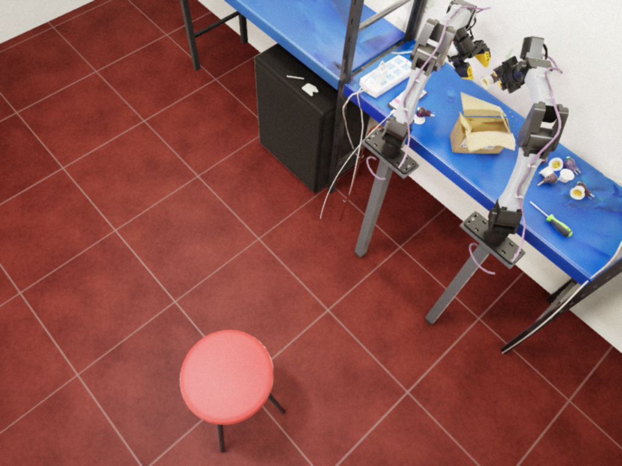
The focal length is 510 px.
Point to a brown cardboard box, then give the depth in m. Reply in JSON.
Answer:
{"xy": [480, 141], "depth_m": 1.740}

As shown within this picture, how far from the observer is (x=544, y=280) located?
242.0cm

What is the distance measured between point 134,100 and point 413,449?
7.686 feet

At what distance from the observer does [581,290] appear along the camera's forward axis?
66.07 inches

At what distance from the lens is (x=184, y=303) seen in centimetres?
233.1

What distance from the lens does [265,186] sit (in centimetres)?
266.6

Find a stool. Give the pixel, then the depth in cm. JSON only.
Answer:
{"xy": [231, 381], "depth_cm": 171.9}

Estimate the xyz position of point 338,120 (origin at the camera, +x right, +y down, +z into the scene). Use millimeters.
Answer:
(116, -483, 2170)

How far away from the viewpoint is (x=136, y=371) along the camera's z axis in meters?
2.173

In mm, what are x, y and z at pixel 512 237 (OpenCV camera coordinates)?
(959, 22, 2410)

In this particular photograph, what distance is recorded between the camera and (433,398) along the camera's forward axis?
7.143ft

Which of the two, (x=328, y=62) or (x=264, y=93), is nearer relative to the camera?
(x=328, y=62)

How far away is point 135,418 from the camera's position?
208.0 cm

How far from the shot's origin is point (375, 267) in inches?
97.19

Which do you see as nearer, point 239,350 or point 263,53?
point 239,350

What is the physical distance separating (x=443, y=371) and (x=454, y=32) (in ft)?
4.702

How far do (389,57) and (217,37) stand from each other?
5.054 ft

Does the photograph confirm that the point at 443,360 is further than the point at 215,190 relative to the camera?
No

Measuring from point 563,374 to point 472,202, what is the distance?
87.5 centimetres
